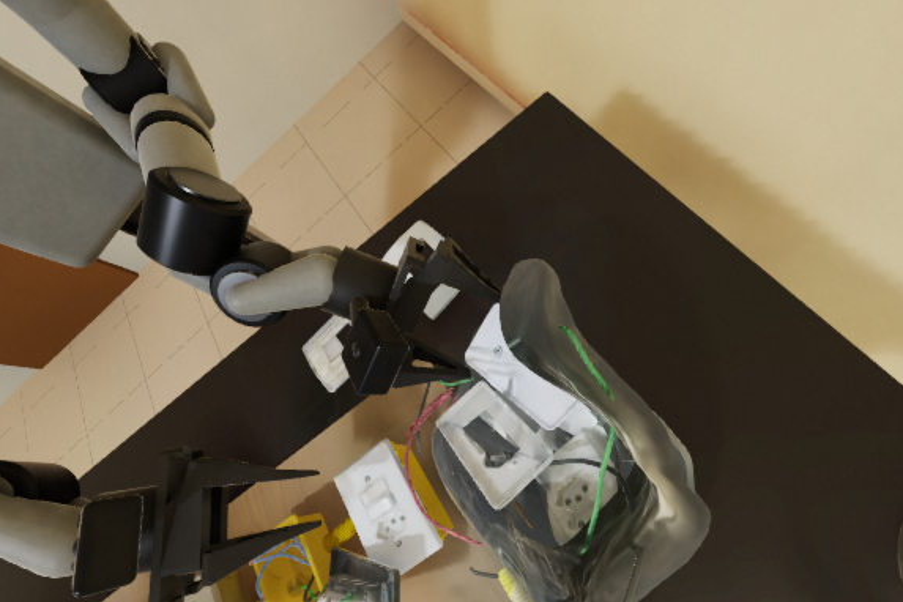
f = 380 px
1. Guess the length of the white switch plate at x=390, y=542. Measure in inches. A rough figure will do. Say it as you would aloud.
Four inches.
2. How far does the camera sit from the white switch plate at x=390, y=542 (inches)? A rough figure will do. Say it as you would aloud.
Fourteen inches.
